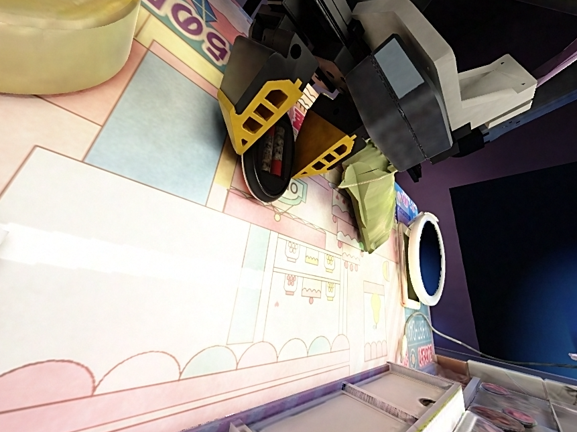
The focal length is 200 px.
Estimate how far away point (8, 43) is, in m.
0.07
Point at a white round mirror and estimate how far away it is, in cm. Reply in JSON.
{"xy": [422, 276], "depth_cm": 34.9}
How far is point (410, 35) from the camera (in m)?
0.07
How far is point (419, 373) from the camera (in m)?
0.25
